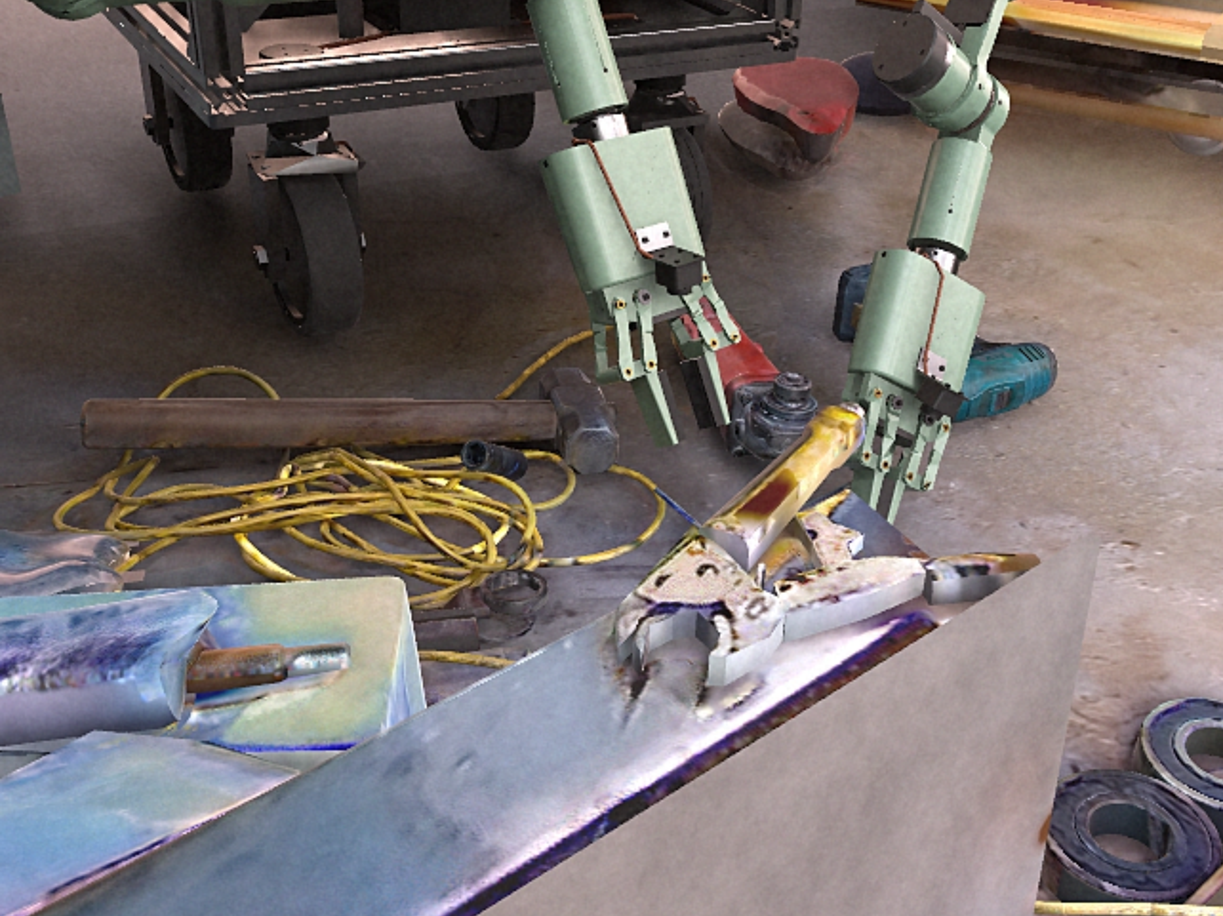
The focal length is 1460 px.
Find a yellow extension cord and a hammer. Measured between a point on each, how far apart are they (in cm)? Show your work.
Yellow extension cord: at (389, 492), depth ≈ 105.1 cm
Hammer: at (252, 423), depth ≈ 106.7 cm
Gap across the image ≈ 11.5 cm
Depth gap = 106.7 - 105.1 = 1.6 cm
Straight-line distance = √(gap across the image² + depth gap²) = √(11.5² + 1.6²) = 11.6 cm
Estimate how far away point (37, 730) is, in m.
0.590
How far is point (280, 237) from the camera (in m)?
1.227
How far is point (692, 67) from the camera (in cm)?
128.5
